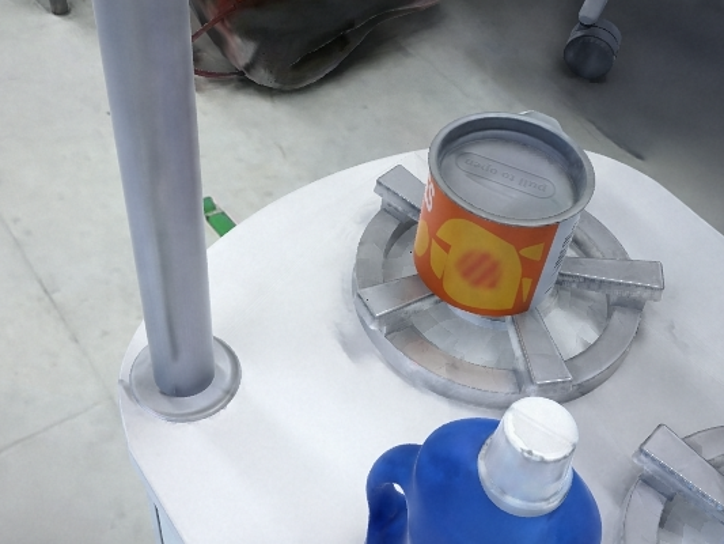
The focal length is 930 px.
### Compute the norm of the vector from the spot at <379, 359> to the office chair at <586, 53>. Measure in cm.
roughly 97.8 centimetres

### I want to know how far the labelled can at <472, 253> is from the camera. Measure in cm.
roughly 36.4 centimetres

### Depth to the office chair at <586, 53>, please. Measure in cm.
roughly 127.0 centimetres

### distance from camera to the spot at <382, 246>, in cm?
roughly 42.9 centimetres

